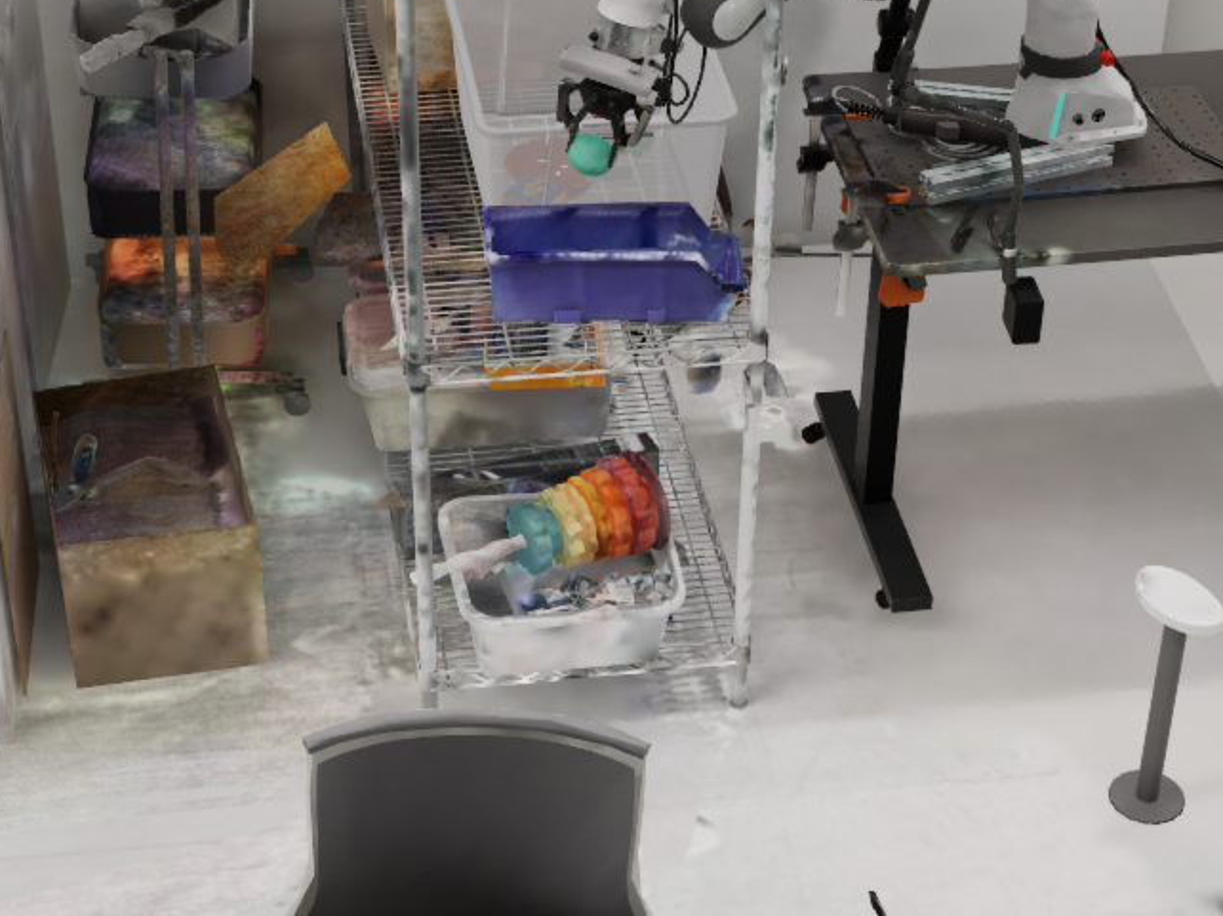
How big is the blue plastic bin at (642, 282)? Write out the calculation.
Actual size ≈ 39.6 cm
Opposite edges: (485, 264), (742, 260)
Size in the image = sqrt((742 - 485)^2 + (264 - 260)^2) = 257 px
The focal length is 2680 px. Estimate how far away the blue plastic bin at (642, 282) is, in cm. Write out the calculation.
Depth = focal length * actual size / size in the image = 2680 * 39.6 / 257 = 412.9 cm
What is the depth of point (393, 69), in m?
4.461
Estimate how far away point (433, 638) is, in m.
4.121
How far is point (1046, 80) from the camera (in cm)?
419.5
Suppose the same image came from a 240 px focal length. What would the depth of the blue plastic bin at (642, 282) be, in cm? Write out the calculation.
Depth = focal length * actual size / size in the image = 240 * 39.6 / 257 = 37.0 cm
